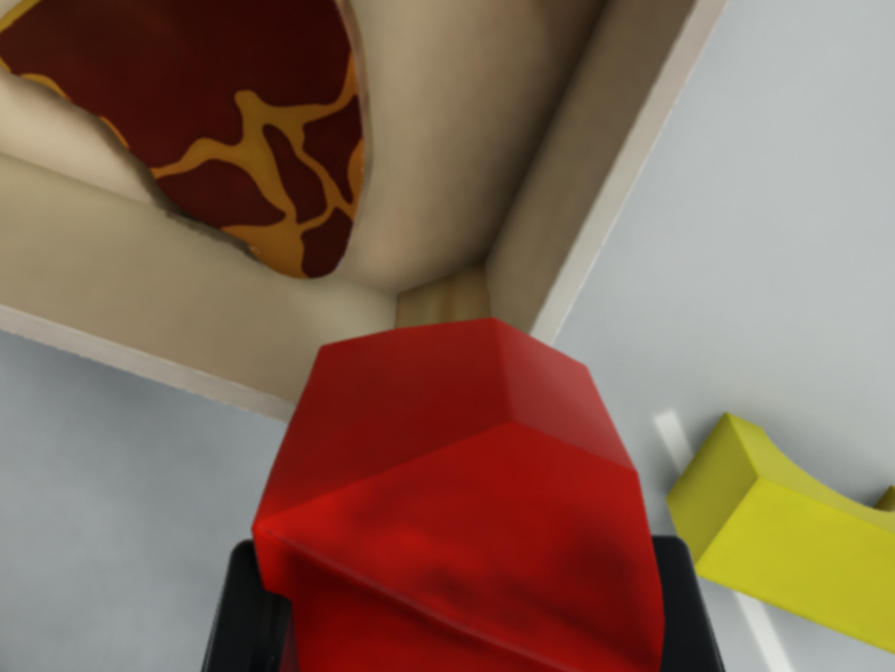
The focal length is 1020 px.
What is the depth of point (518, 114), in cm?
21.3
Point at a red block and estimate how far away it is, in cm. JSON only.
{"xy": [421, 494], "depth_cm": 9.9}
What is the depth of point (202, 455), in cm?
25.4
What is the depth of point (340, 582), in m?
0.094
